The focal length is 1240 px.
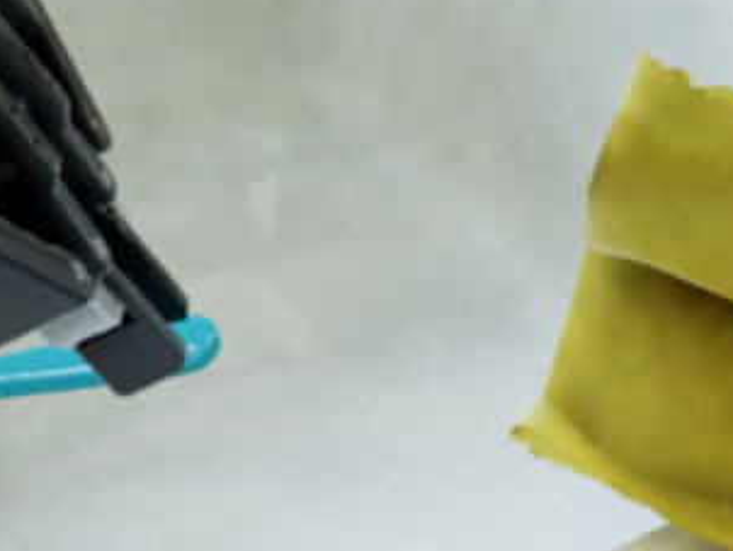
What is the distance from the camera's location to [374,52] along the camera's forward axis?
634mm

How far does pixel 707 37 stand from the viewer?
1.521 ft

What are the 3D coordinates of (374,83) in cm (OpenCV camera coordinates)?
(0.5, -9.7, 63.5)

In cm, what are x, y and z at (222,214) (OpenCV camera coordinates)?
(-6.7, -2.8, 59.1)

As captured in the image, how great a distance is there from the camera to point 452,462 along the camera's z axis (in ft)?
1.482

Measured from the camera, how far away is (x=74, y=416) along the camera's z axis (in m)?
0.472

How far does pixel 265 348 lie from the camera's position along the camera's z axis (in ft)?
1.664

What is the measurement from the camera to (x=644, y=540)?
0.172 m

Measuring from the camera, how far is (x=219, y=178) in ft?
2.030

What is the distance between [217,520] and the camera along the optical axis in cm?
42.8

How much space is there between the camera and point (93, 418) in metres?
0.471

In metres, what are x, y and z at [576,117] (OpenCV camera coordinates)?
(0.089, -0.067, 0.520)
